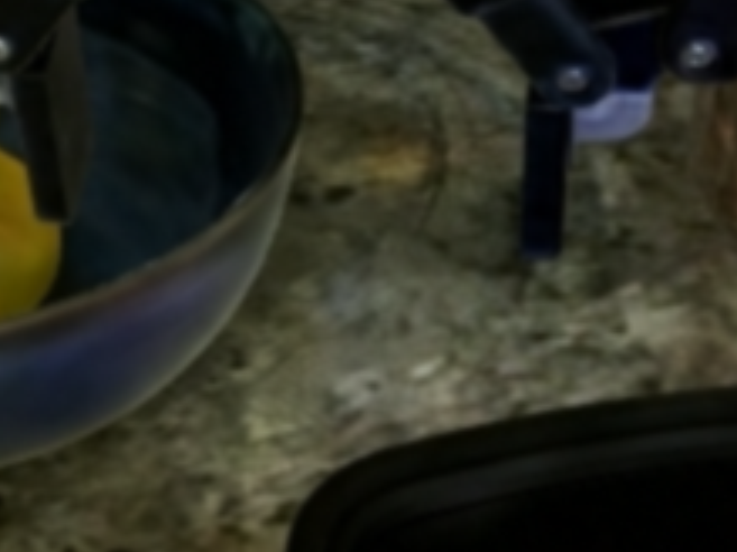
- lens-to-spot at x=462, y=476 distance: 0.41 m
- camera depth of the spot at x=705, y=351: 0.51 m
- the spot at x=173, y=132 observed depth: 0.53 m
